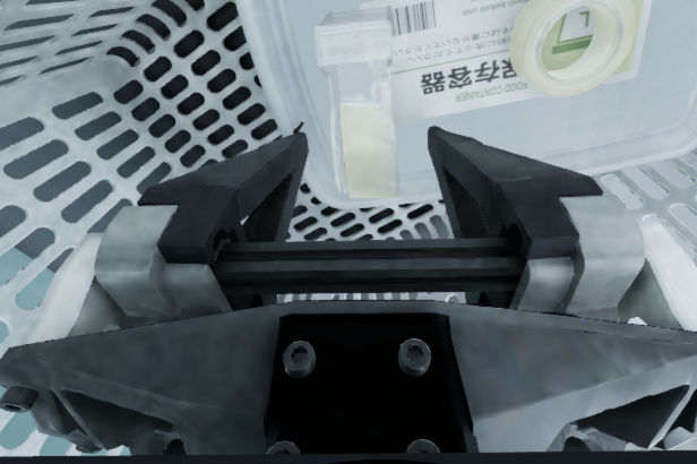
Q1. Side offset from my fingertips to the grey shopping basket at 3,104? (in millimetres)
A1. That's 176 mm to the left.

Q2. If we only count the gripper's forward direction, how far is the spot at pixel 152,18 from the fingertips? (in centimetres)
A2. Approx. 10.1 cm.

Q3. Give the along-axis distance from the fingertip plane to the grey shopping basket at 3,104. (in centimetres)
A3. The grey shopping basket at 3,104 is 2.0 cm ahead.

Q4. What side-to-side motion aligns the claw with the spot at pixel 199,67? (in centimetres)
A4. 11.2 cm to the left, approximately.

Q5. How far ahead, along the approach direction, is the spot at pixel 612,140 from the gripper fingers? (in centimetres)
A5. About 1.0 cm, forward only.

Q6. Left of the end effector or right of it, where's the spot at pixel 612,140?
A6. Going by the photo, right.

